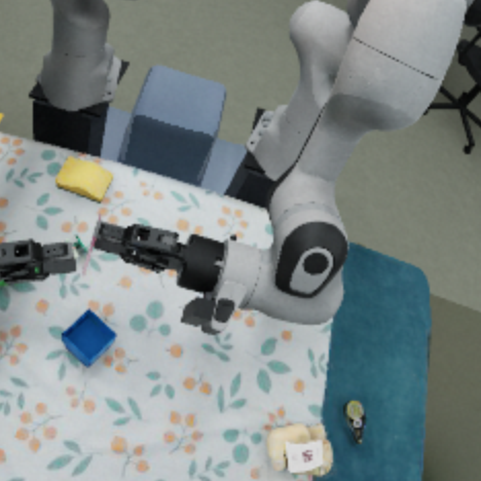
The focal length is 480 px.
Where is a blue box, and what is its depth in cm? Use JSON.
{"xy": [85, 340], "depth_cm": 74.5}
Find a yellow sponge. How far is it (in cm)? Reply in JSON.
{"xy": [91, 188], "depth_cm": 85.3}
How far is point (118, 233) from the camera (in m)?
0.596
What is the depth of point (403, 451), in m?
0.835
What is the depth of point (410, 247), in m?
2.077
